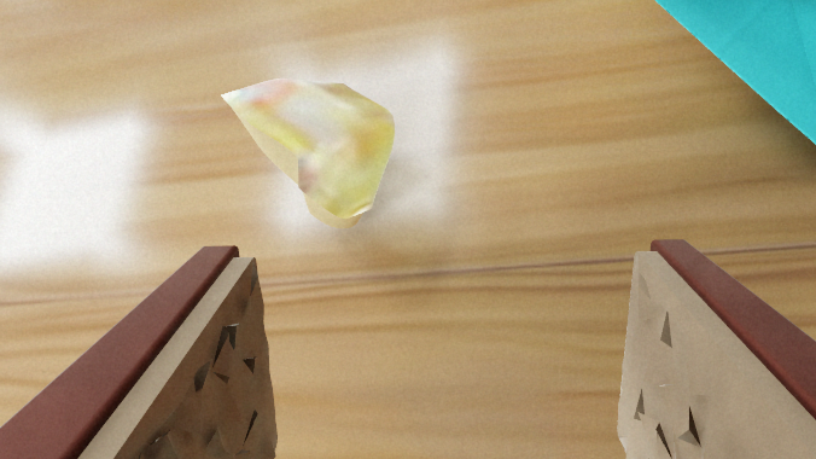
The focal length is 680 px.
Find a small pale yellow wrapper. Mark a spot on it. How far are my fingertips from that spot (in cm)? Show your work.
Where the fingertips would meet: at (448, 349), depth ≈ 7.3 cm
Small pale yellow wrapper: at (307, 120), depth ≈ 26.4 cm
Forward = object depth − fingertip depth = 26.4 − 7.3 = 19.1 cm
Right of the fingertips ≈ -5.9 cm
Down from the fingertips ≈ -7.0 cm
Distance = √(forward² + right² + down²) = √(19.1² + (-5.9)² + (-7.0)²) = 21.2 cm
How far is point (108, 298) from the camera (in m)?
0.329
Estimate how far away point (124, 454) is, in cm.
3.8
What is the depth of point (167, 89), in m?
0.376
